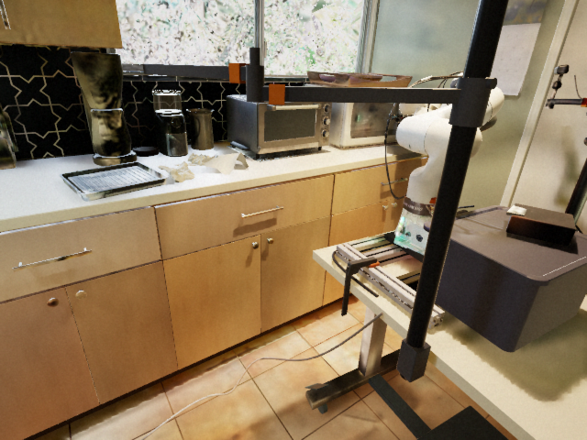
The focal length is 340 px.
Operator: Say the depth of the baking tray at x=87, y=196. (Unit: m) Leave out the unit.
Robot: 1.04
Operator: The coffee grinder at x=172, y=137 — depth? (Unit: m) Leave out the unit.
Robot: 1.50
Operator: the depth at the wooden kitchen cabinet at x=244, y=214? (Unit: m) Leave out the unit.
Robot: 1.34
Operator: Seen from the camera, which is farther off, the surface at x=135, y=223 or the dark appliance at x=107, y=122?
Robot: dark appliance at x=107, y=122
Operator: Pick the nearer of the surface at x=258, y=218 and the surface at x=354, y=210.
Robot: surface at x=258, y=218
